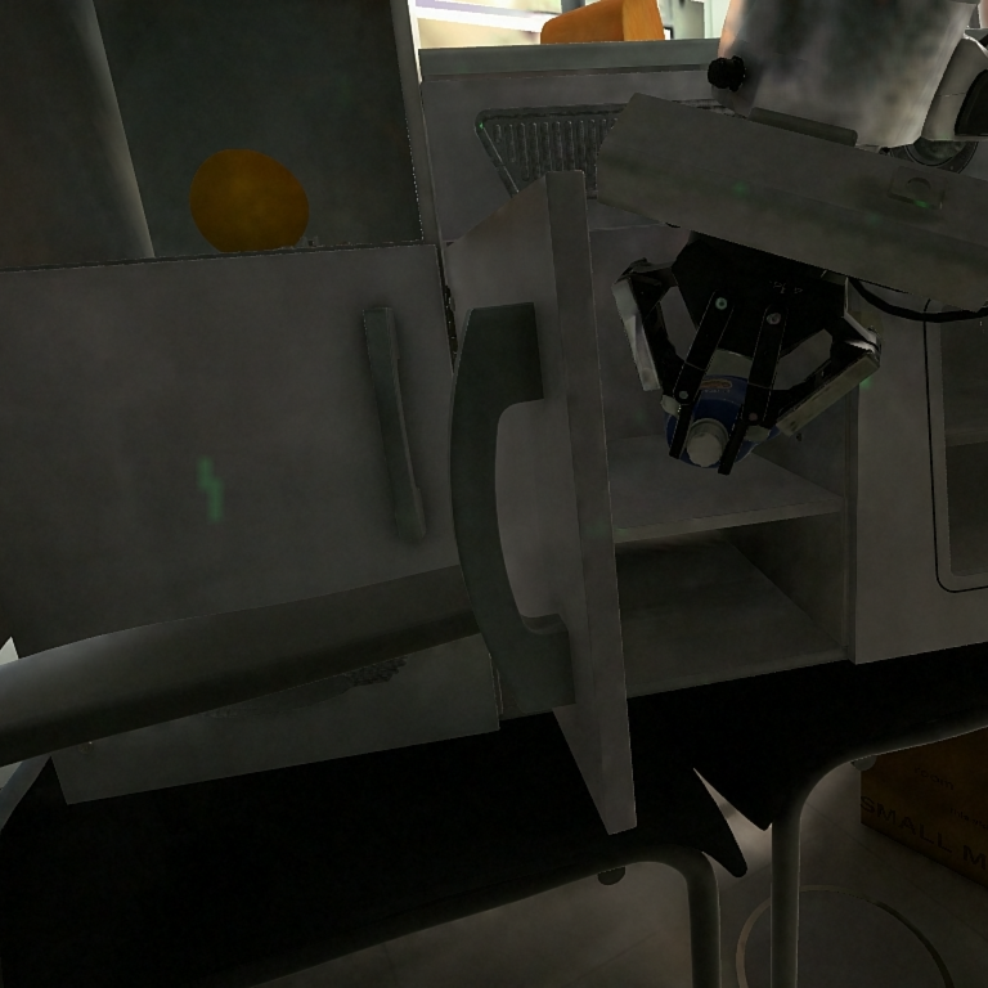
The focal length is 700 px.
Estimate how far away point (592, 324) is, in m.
0.17
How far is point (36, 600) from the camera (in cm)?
37.8
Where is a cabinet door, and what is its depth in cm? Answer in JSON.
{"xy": [528, 413], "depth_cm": 22.2}
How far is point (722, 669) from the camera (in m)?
0.48
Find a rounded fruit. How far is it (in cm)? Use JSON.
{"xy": [229, 200], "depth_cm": 39.5}
